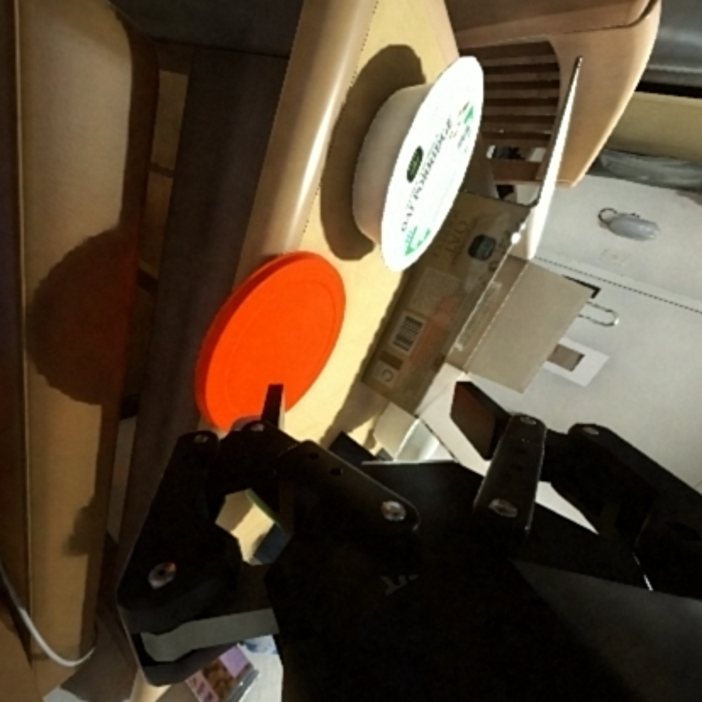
From where the picture was taken, the cardboard box at (462,260) is about 16.3 inches away.
Comparing the spot at (453,382) and the orange round disc at (294,351), the more distant object is the spot at (453,382).
The distance of the orange round disc at (294,351) from the cardboard box at (462,260) is about 10.0 inches.
Looking through the camera, the spot at (246,56) is about 8.7 inches away.
A string stretched from the spot at (453,382) to the spot at (144,662) would measure 26.5 inches.
Between the spot at (144,662) and the spot at (9,323), the one closer to the camera is the spot at (144,662).
Along the optical axis, the spot at (602,51) is offset behind the spot at (277,363) by 4.8 inches.
